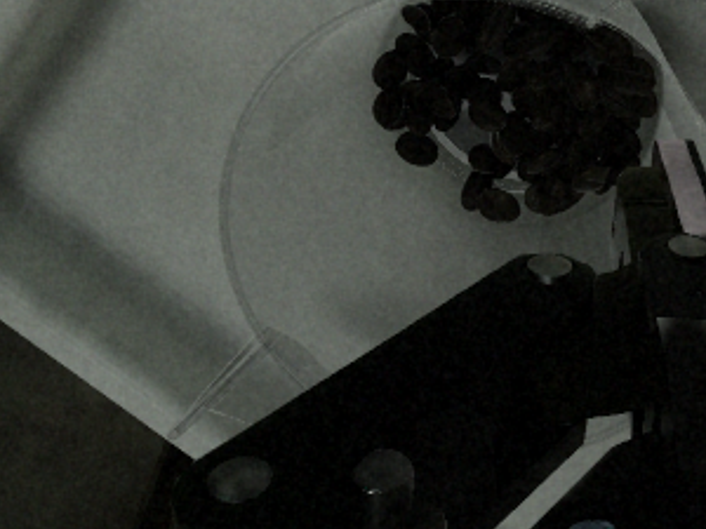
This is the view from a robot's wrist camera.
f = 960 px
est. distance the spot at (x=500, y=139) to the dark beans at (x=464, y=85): 1.6 cm
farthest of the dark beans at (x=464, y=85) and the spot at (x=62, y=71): the spot at (x=62, y=71)
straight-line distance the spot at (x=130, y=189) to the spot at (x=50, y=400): 114.6 cm
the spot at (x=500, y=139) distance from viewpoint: 21.0 cm
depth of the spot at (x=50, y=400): 135.1 cm
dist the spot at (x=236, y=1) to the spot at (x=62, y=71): 5.3 cm
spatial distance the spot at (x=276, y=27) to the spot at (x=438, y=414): 15.9 cm
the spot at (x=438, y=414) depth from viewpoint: 9.9 cm
